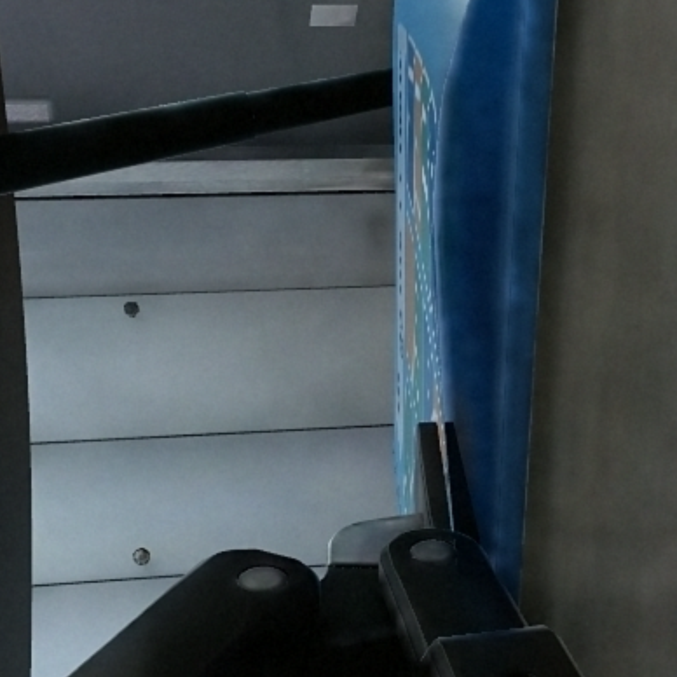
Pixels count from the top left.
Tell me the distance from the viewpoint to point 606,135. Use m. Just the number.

0.104

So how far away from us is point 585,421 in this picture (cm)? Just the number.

11.3

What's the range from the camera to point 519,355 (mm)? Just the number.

108

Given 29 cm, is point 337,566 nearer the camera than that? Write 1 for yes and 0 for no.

1

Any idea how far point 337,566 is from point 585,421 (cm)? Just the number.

3.5

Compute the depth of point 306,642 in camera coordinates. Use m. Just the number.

0.115

